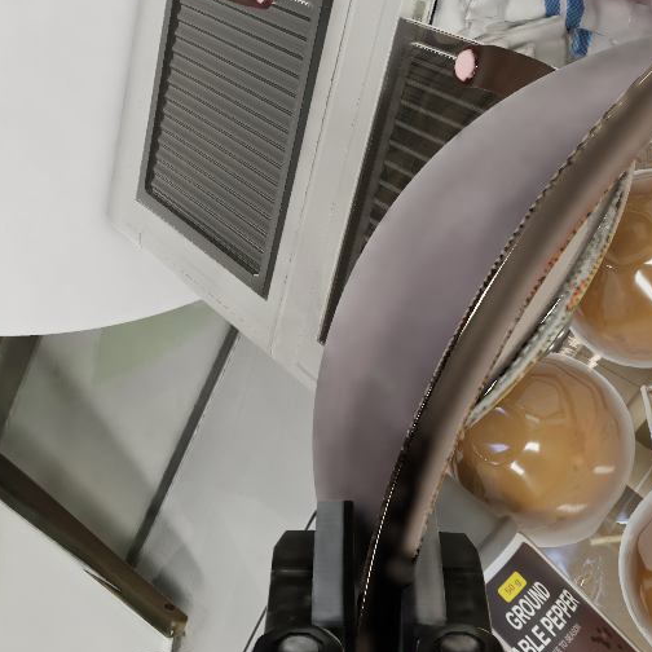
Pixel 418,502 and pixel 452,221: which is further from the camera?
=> Pixel 452,221.
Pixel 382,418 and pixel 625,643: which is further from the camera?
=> Pixel 625,643.
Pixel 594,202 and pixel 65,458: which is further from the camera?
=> Pixel 65,458.
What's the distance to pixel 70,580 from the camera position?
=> 117.9 centimetres.
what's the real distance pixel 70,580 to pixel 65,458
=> 33.1 centimetres.
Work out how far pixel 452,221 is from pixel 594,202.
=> 3.3 centimetres.
